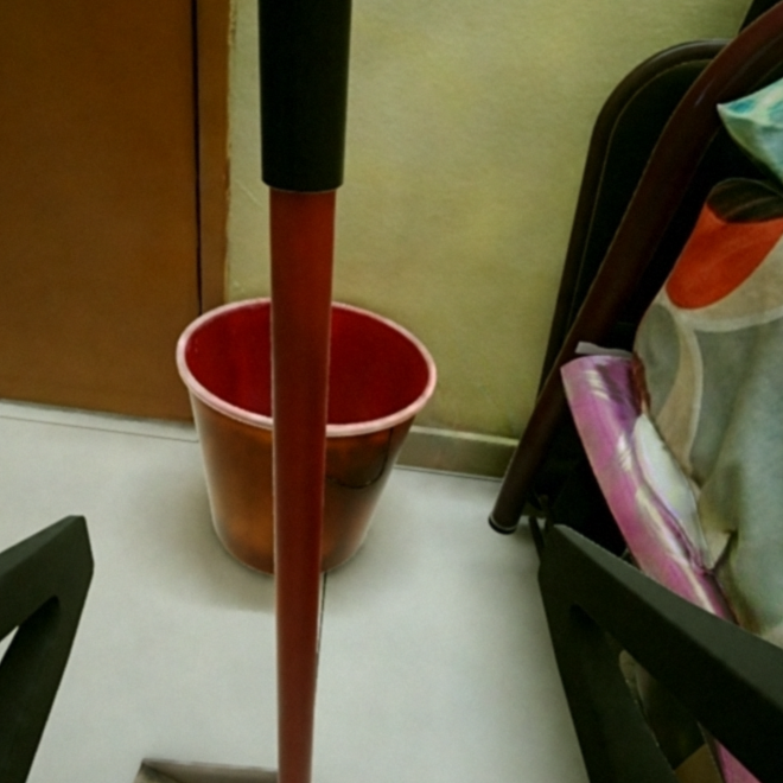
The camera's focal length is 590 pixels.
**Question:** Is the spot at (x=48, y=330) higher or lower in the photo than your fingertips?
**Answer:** The spot at (x=48, y=330) is higher in the photo.

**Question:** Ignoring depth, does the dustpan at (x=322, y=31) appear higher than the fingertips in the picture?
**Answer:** Yes.

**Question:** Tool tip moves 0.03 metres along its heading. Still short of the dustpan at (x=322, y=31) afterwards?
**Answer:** Yes.

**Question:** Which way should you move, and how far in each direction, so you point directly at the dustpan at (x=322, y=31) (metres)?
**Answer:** 0.001 metres to the right and 0.092 metres up to line up with the dustpan at (x=322, y=31).

